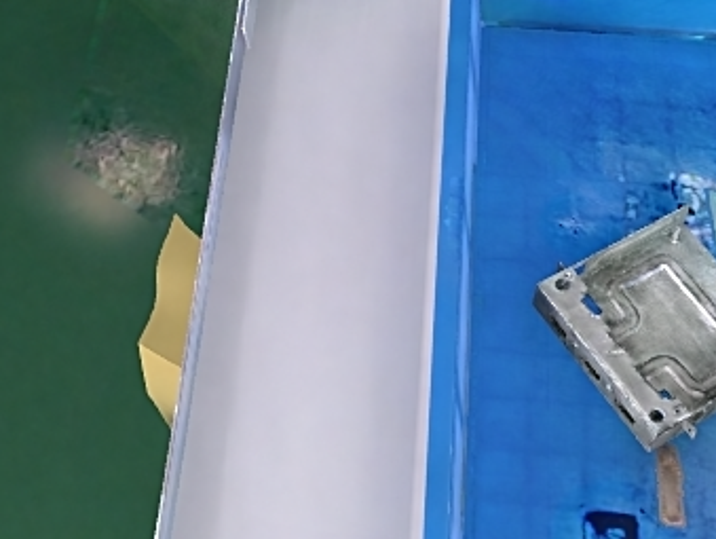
I'm trying to figure out how much farther back pixel <144, 129> is than pixel <505, 36>. Any idea? Answer in inches. Just the number.
65.1
I'm trying to figure out how much farther back pixel <3, 330> is than pixel <292, 51>. Any idea? Answer in inches. Just the number.
57.6
I'm trying to figure out how much farther back pixel <203, 115> is than pixel <638, 5>. Any idea? Answer in inches. Just the number.
65.5
Compute the depth of pixel <461, 521> in camera coordinates. Answer in inches. Just the number.
32.1
Pixel <292, 51> is how far from pixel <3, 330>? Answer in inches. Just the number.
62.1
